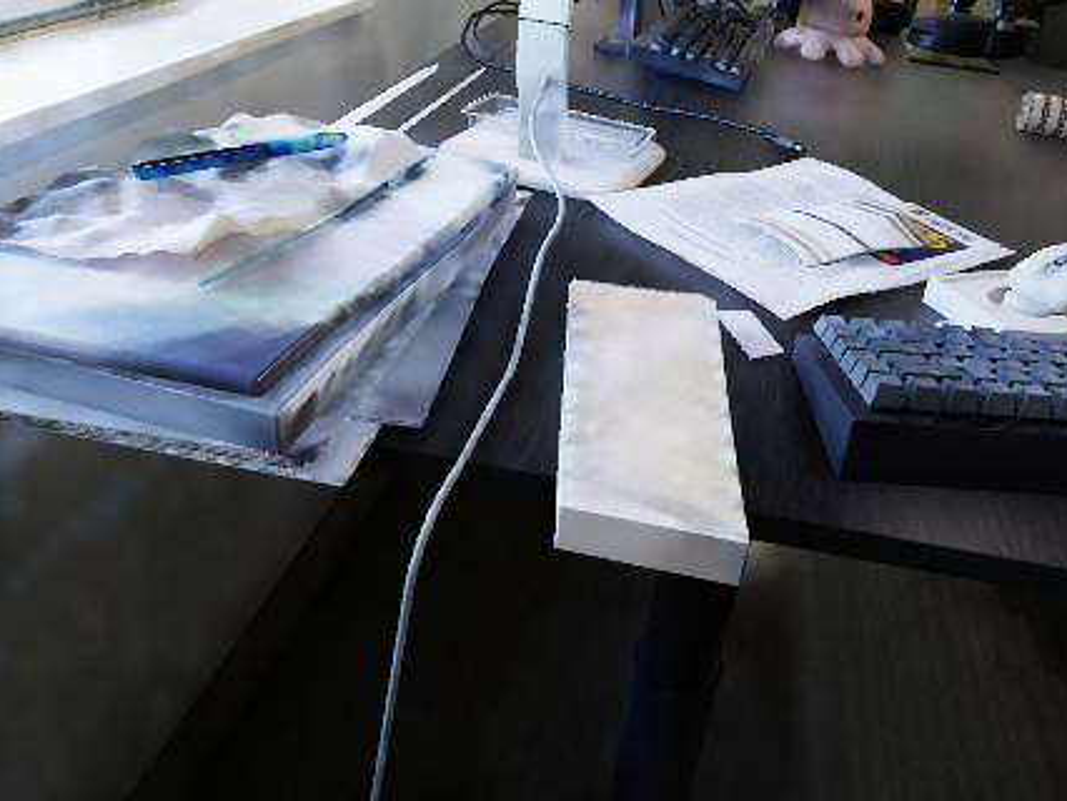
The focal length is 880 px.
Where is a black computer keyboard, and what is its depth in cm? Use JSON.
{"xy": [742, 38], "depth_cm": 123.9}
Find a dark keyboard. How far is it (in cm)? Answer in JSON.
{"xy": [890, 369], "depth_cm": 46.8}
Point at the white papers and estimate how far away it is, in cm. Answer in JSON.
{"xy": [775, 271], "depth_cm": 63.6}
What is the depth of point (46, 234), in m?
0.452
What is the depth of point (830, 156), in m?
0.923
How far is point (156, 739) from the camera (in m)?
0.938
